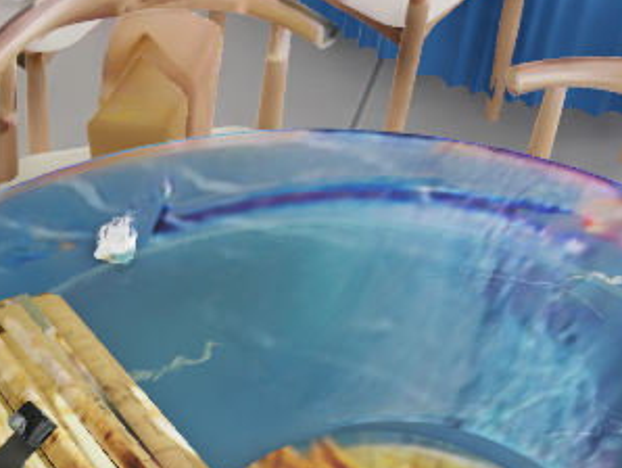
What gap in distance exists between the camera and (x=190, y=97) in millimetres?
2086

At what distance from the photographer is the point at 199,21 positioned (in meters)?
2.089

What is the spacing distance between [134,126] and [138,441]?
62.4 centimetres

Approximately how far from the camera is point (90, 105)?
119.92 inches

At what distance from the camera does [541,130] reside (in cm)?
223.7

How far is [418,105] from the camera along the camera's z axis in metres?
3.156

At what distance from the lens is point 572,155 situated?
310.1 cm

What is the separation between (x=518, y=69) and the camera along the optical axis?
2144mm

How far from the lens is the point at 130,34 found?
2.120 metres

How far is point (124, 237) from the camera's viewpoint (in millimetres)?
1725

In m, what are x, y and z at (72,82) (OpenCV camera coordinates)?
(-0.460, -0.292, 3.087)

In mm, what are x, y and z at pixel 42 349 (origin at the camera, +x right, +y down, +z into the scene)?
(-257, 111, 1552)

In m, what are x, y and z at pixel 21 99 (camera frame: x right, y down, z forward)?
(-0.545, -0.255, 3.037)
